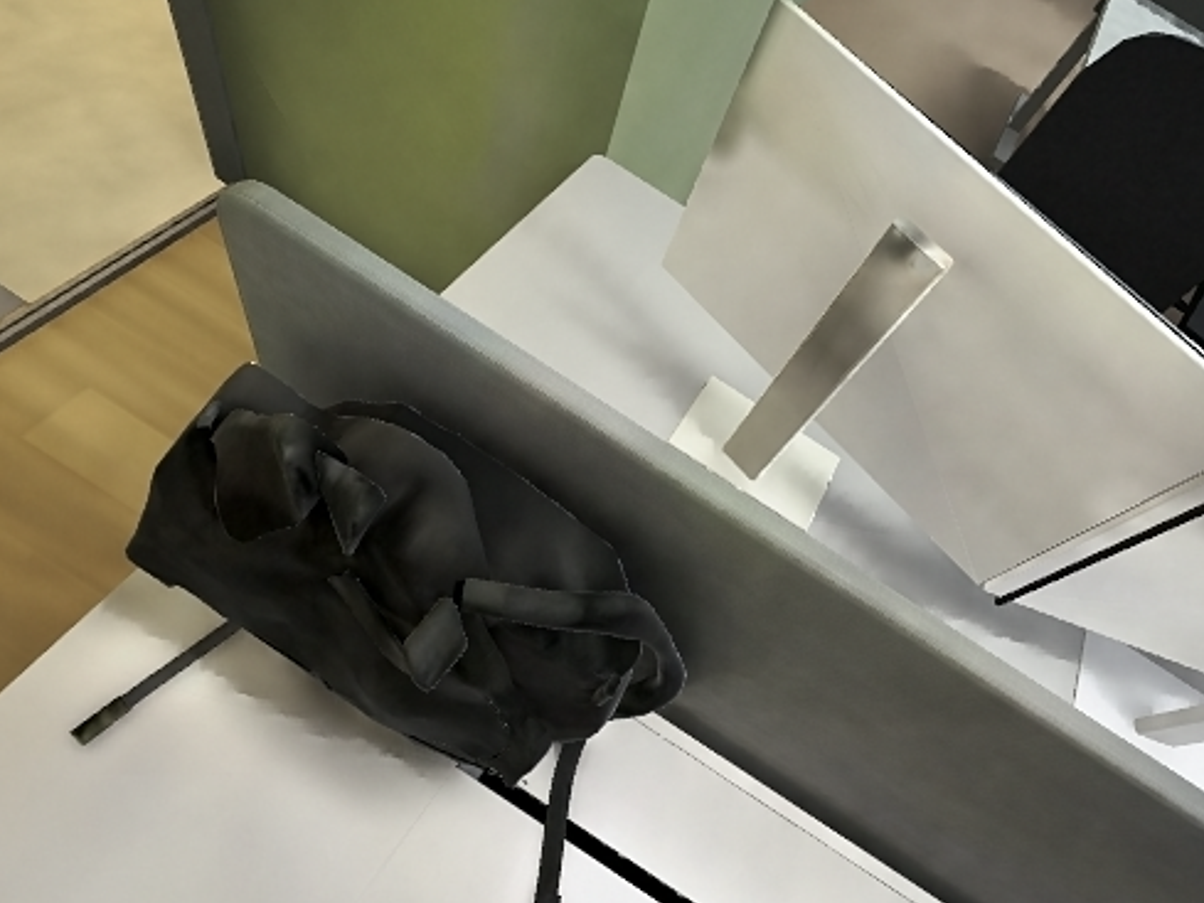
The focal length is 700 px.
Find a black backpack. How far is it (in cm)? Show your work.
Position in the image: (323, 547)
Edge pixels: (135, 530), (605, 725)
Apparent size = sqrt((605 - 135)**2 + (725 - 530)**2) = 509 px
True size ~ 39.4 cm
Distance from the camera = focal length * true size / apparent size = 700 * 39.4 / 509 = 54.2 cm
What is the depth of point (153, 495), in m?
0.52
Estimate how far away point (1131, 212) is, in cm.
137.7
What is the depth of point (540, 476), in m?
0.59
